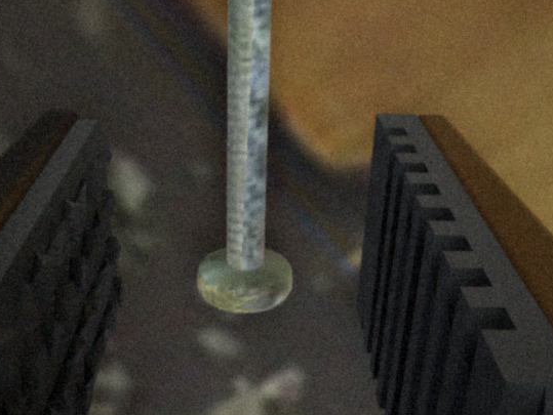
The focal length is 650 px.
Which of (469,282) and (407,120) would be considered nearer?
(469,282)

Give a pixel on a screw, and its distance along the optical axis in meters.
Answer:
[269, 274], 0.081 meters

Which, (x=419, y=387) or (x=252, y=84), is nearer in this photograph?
(x=419, y=387)

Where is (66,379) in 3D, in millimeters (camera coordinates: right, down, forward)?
(-16, 13, 50)

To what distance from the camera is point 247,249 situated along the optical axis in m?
0.080

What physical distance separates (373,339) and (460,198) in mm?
22

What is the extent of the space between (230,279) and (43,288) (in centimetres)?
3.7

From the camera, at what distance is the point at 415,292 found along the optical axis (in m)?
0.051

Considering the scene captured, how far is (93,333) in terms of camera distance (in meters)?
0.062

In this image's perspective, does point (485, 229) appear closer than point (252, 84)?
Yes

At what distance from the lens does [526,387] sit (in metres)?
0.032

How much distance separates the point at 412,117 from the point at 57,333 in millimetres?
38

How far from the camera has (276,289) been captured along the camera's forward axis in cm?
8.0

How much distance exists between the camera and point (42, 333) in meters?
0.047

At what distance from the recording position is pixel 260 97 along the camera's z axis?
73mm

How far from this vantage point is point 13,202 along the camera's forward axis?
0.155 ft

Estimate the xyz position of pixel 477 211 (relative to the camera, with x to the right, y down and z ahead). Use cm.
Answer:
(1.5, 0.0, 4.7)

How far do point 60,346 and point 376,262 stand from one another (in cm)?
3.0
